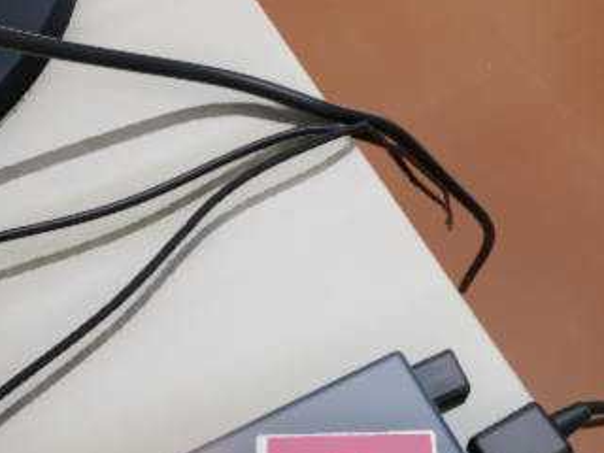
The camera is separated from point 440,36 by 130.7 cm.
Point 352,70 sits 127.7 cm from the camera.
Of point 119,138 and point 259,399, the one with the larger depth is point 119,138.
Seen from the camera, point 121,136 lies at a depth of 26.4 cm.
As far as I can tell, point 250,57 is 28.0 cm from the camera.
Point 569,259 has a depth from the camera of 108.2 cm.
